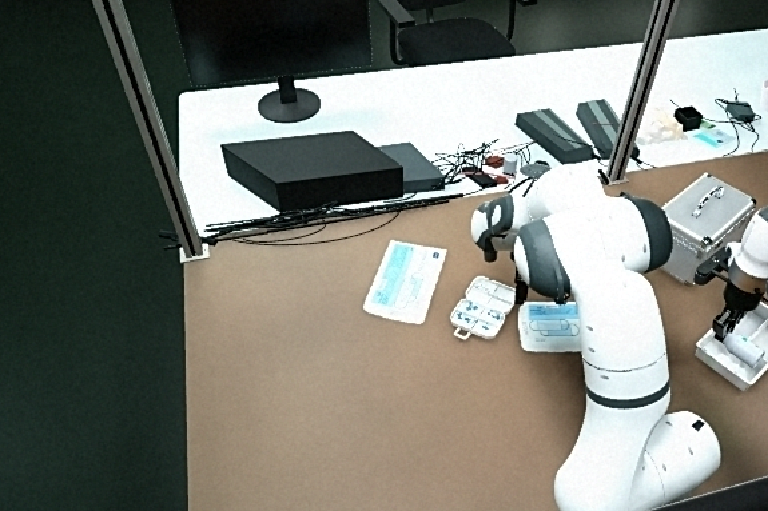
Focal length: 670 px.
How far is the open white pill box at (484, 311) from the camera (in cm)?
163.9
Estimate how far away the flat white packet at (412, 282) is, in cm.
169.2
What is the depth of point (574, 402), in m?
1.428
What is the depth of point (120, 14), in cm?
119.1
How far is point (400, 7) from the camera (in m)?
2.789
